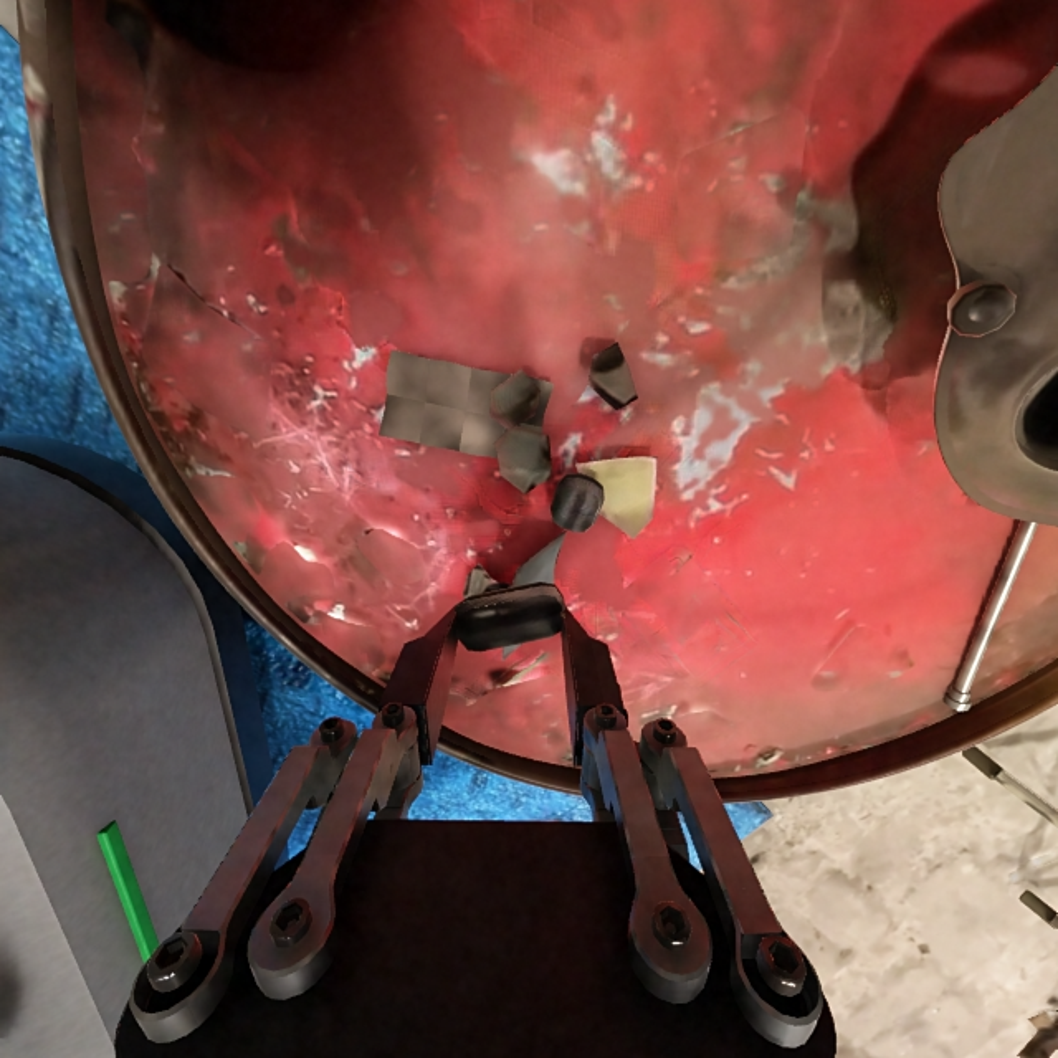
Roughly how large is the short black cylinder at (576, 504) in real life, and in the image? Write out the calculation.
Physical size: about 2.6 cm
Opposite edges: (568, 530), (586, 474)
Size in pixels = sqrt((586 - 568)^2 + (530 - 474)^2) = 59 px
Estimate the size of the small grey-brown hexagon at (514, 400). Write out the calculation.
Physical size: about 2.2 cm
Opposite edges: (491, 418), (536, 385)
Size in pixels = sqrt((536 - 491)^2 + (418 - 385)^2) = 56 px
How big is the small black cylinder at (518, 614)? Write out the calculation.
Physical size: about 3.9 cm
Opposite edges: (456, 627), (565, 605)
Size in pixels = sqrt((565 - 456)^2 + (627 - 605)^2) = 111 px
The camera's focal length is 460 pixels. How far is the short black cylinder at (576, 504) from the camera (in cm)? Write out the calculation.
Distance = focal length * physical size / size in pixels = 460 * 2.6 / 59 = 20.3 cm
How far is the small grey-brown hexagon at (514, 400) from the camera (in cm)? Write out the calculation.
Distance = focal length * physical size / size in pixels = 460 * 2.2 / 56 = 18.1 cm
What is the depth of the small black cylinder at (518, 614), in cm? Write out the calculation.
Distance = focal length * physical size / size in pixels = 460 * 3.9 / 111 = 16.2 cm
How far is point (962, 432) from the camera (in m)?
0.144
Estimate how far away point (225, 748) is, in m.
0.388
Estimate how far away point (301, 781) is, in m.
0.084
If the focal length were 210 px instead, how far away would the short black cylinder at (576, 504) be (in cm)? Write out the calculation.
Distance = focal length * physical size / size in pixels = 210 * 2.6 / 59 = 9.3 cm
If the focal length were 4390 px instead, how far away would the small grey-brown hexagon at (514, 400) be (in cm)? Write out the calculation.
Distance = focal length * physical size / size in pixels = 4390 * 2.2 / 56 = 172.5 cm
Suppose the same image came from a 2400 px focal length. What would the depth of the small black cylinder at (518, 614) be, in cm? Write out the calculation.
Distance = focal length * physical size / size in pixels = 2400 * 3.9 / 111 = 84.3 cm
